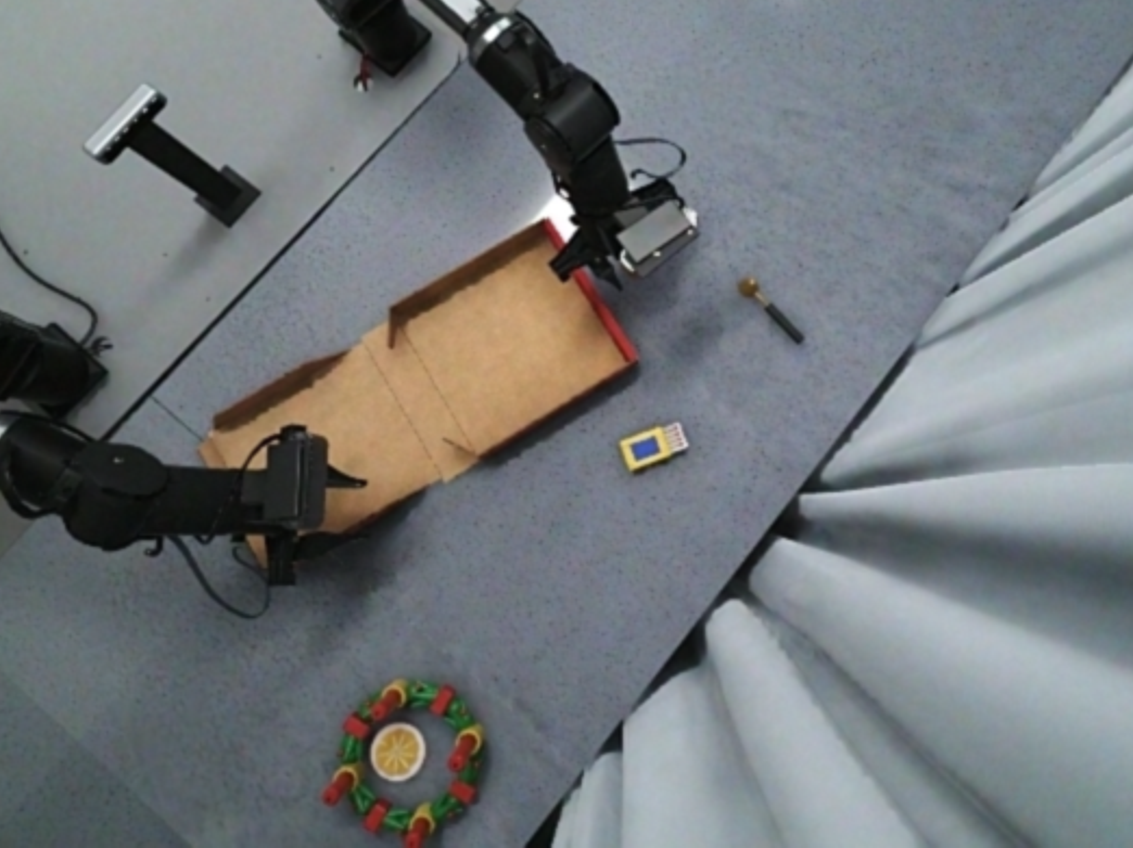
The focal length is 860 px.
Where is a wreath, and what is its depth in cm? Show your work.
Pixel: (352, 751)
Endpoints: (349, 799), (472, 719)
Apparent size = √((472 - 349)² + (799 - 719)²) = 147 px
Actual size ≈ 13.9 cm
Distance = focal length × actual size / apparent size = 860 × 13.9 / 147 = 81.3 cm
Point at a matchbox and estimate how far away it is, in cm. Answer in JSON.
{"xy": [643, 447], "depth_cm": 92.6}
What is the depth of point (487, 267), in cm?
96.5
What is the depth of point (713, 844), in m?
0.518
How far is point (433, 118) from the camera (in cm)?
99.8
